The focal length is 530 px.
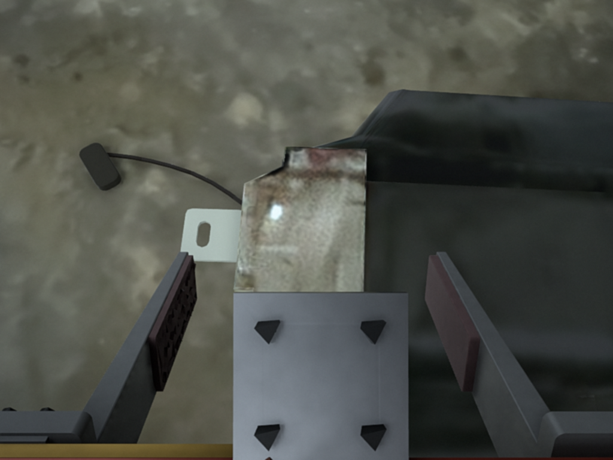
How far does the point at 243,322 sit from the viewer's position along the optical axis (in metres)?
0.08

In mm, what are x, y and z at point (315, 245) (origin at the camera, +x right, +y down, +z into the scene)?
(4, 7, 243)

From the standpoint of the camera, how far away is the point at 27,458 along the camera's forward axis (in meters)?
0.09

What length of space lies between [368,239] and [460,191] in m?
0.05

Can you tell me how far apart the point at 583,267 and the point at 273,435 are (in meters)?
0.22

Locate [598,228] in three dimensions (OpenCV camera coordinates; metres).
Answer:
(0.140, -0.001, 0.255)

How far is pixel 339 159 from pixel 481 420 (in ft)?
0.47

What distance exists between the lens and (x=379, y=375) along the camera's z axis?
8.2 cm

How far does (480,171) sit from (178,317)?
0.18 meters

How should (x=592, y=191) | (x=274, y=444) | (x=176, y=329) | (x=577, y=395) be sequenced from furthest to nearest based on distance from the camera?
(x=592, y=191), (x=577, y=395), (x=176, y=329), (x=274, y=444)

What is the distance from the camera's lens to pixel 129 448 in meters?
0.10

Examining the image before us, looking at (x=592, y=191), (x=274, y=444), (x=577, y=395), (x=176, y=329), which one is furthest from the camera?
(x=592, y=191)

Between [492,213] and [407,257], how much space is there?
0.159 feet

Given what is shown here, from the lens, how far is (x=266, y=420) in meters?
0.08

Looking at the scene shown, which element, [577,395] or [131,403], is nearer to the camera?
[131,403]

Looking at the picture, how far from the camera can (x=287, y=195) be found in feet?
0.83

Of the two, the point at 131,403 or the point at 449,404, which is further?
the point at 449,404

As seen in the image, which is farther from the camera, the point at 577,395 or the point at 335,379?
the point at 577,395

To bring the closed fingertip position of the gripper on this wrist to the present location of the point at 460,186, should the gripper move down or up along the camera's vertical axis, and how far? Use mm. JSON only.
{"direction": "up", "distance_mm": 39}

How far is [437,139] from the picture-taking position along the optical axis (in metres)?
0.28

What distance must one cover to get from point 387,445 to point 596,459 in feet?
0.14

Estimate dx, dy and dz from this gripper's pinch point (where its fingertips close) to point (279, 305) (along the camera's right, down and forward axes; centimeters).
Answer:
(-0.6, -0.6, -12.0)

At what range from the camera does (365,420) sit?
82mm

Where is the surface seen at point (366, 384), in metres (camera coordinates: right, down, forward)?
(0.009, 0.024, 0.082)

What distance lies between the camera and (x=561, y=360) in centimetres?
23.5

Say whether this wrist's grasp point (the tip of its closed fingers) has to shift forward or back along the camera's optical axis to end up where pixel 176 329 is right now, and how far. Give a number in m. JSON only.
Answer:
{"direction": "back", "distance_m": 0.030}

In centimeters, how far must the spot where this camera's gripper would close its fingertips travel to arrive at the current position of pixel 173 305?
5.6
